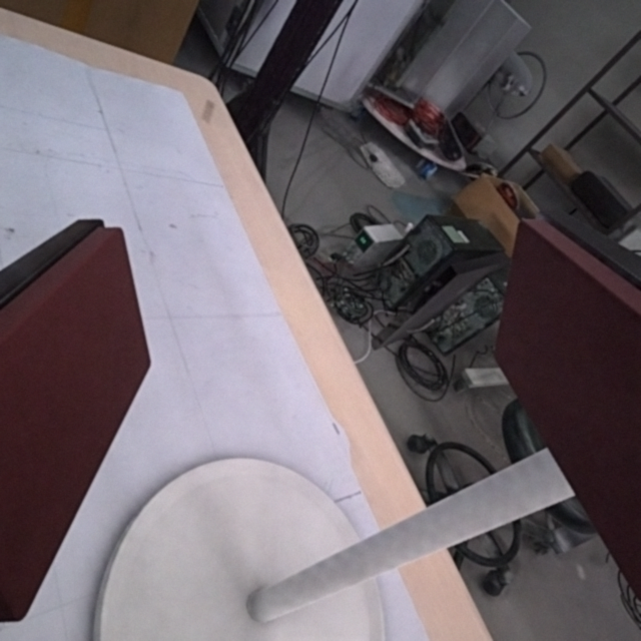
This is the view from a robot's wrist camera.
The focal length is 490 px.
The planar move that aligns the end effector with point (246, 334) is 6.7 centimeters to the left and 21.7 centimeters down.
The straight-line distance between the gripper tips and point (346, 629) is 36.3 centimeters.
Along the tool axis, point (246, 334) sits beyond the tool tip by 35.8 centimeters.
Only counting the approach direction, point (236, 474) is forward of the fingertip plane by 21.1 centimeters.
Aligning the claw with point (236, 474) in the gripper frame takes 6.1 centimeters to the left and 25.7 centimeters down.
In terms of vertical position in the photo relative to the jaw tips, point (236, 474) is further down.
